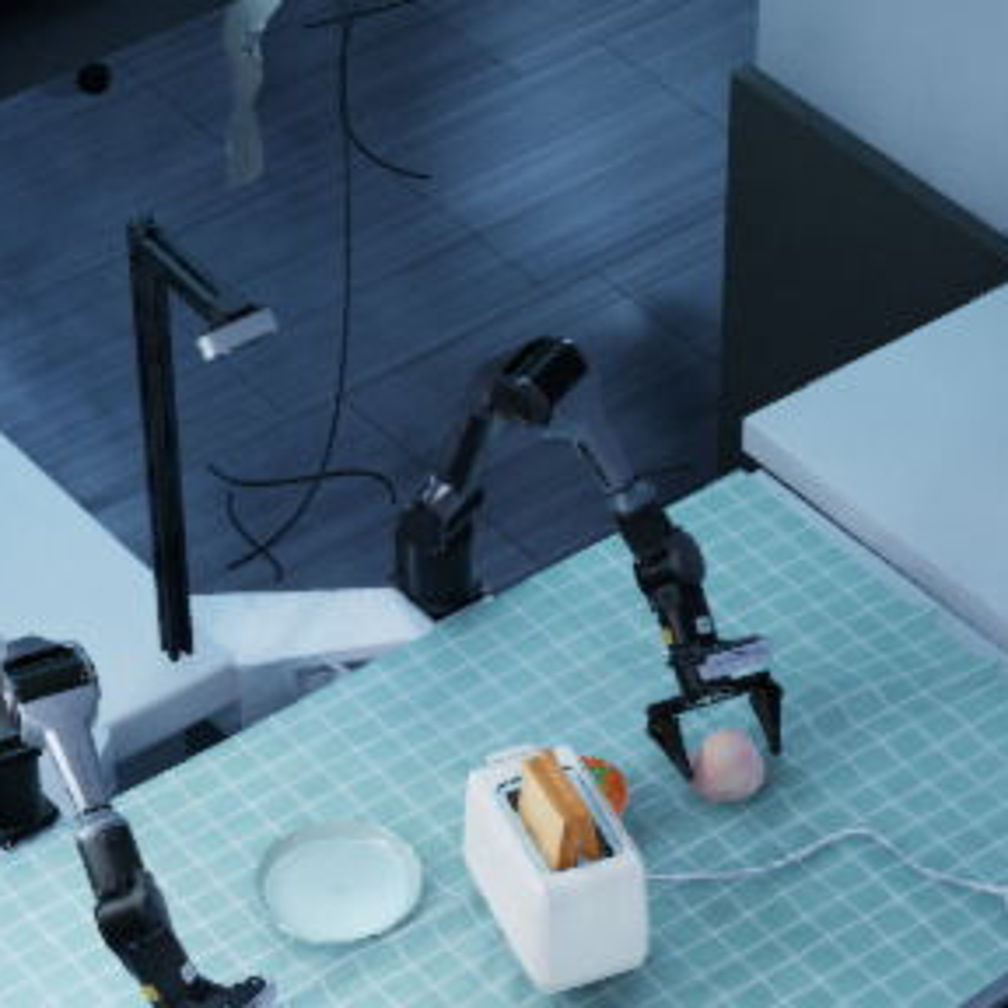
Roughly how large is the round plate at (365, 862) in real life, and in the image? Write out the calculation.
Physical size: about 18.2 cm
Edge pixels: (252, 882), (422, 882)
Size in pixels = 422 - 252 = 170 px
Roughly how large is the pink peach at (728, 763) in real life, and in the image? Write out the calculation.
Physical size: about 8.0 cm
Edge pixels: (728, 728), (728, 801)
Size in pixels = 801 - 728 = 73 px
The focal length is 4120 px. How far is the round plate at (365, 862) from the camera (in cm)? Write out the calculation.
Distance = focal length * physical size / size in pixels = 4120 * 18.2 / 170 = 441.1 cm
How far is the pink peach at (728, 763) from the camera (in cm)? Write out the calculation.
Distance = focal length * physical size / size in pixels = 4120 * 8.0 / 73 = 451.5 cm
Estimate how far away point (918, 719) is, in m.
4.584
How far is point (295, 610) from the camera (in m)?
4.829
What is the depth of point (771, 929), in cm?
435.7
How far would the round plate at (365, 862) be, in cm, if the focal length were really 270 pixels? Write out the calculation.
Distance = focal length * physical size / size in pixels = 270 * 18.2 / 170 = 28.9 cm
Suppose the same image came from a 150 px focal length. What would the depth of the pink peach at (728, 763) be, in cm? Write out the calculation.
Distance = focal length * physical size / size in pixels = 150 * 8.0 / 73 = 16.4 cm
